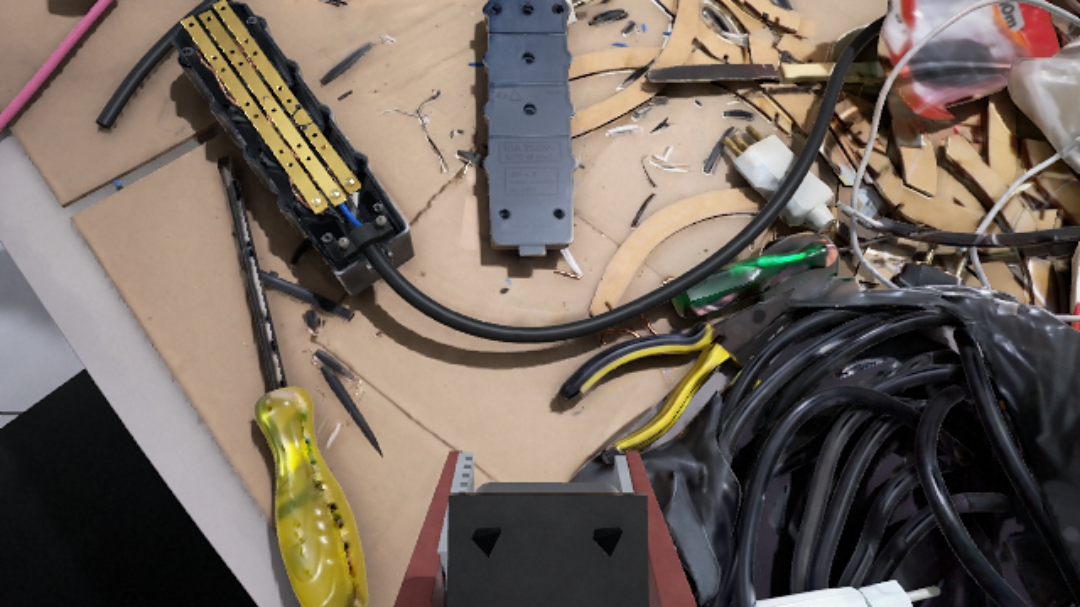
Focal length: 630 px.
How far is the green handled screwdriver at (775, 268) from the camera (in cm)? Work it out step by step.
Physical size ~ 9.8 cm
Edge pixels: (673, 304), (836, 247)
Size in pixels = sqrt((836 - 673)**2 + (304 - 247)**2) = 173 px
Distance from the camera = focal length * physical size / size in pixels = 630 * 9.8 / 173 = 35.7 cm
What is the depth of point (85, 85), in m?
0.365
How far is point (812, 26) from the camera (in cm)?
42.9
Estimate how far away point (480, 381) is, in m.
0.334
